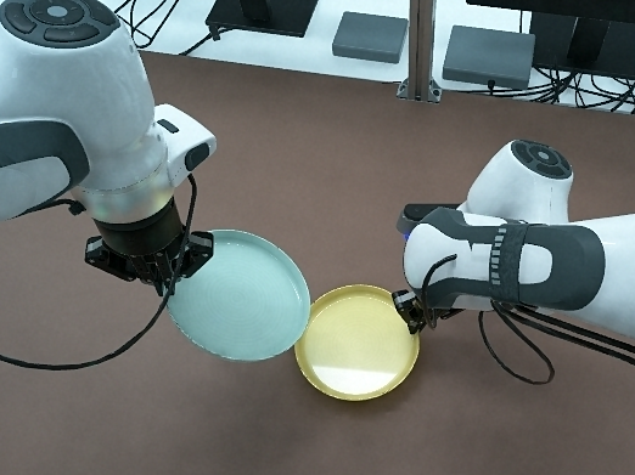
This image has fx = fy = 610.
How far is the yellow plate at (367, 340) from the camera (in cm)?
94.9
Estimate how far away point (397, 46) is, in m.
1.220
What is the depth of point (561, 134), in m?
1.119
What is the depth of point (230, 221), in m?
1.044
